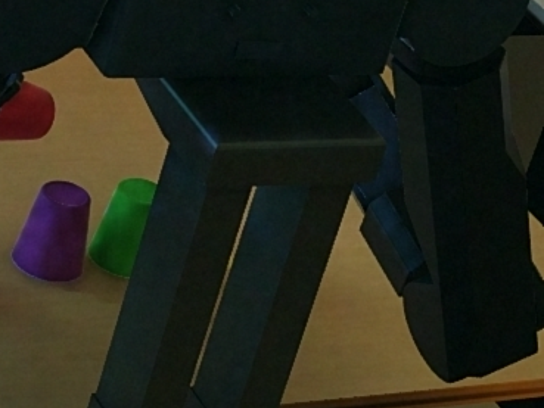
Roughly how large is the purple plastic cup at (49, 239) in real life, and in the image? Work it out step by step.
Real span ≈ 10.3 cm
Edges: (45, 281), (57, 179)
Span in pixels = √((57 - 45)² + (281 - 179)²) = 103 px
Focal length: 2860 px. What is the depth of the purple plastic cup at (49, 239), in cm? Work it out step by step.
Distance from the camera = focal length · real span / span in pixels = 2860 · 10.3 / 103 = 286.0 cm
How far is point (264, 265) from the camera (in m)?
2.336
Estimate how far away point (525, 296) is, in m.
2.560
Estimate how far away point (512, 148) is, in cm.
247.2
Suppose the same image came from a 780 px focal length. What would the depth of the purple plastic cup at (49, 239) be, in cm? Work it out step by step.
Distance from the camera = focal length · real span / span in pixels = 780 · 10.3 / 103 = 78.0 cm
